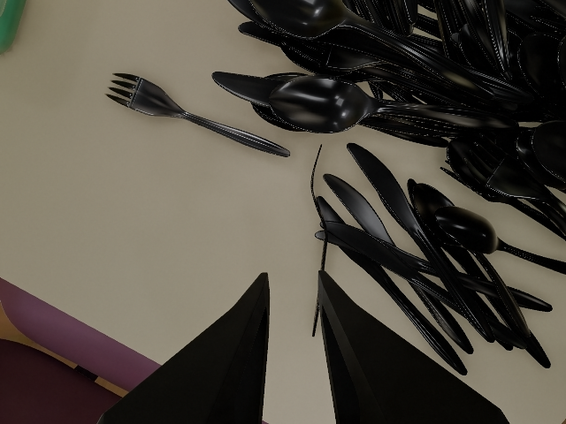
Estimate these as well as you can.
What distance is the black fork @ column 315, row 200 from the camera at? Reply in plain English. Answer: The black fork @ column 315, row 200 appears at a camera distance of 170 mm.
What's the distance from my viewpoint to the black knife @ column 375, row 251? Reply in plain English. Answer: The distance from the camera to the black knife @ column 375, row 251 is 188 mm.
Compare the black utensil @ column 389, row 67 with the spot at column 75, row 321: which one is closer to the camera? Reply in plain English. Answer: The nearer to the camera, of the black utensil @ column 389, row 67 and the spot at column 75, row 321, is the black utensil @ column 389, row 67.
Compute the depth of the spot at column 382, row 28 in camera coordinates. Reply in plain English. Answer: Measured from the camera, the spot at column 382, row 28 is 126 mm away.
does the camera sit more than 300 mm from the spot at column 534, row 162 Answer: no
